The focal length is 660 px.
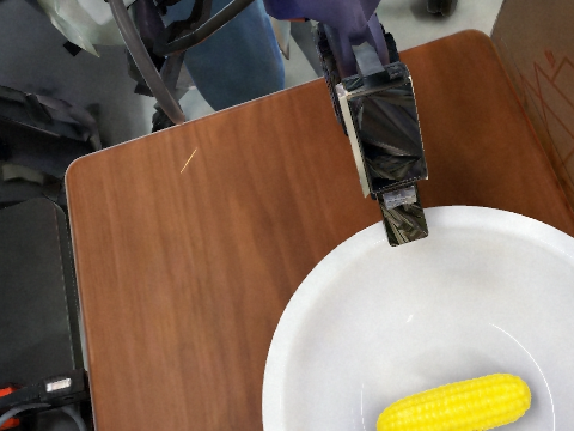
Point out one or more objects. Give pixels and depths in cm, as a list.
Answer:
- grey cable [10, 413]: 47.0 cm

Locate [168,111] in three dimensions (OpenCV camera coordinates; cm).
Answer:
(-4.1, -3.6, 23.0)

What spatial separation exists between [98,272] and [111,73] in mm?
1157

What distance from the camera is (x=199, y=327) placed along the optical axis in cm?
45.4

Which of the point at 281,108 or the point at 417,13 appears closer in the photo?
the point at 281,108

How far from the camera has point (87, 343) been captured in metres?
0.467

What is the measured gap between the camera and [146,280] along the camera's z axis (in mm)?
475

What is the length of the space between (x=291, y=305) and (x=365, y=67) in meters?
0.149

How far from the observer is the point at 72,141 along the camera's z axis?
1352 millimetres

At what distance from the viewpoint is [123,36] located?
8.31 inches

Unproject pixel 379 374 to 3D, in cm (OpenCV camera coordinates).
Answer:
(5.8, 9.9, 41.2)

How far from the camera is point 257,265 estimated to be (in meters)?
0.462

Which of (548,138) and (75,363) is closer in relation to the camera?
(548,138)

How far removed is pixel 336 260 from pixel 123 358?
177 millimetres

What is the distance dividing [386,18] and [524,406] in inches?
47.63

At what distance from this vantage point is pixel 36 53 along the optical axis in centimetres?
161.8

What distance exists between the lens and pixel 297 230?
46.5 cm

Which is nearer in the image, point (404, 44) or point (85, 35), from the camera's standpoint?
point (85, 35)
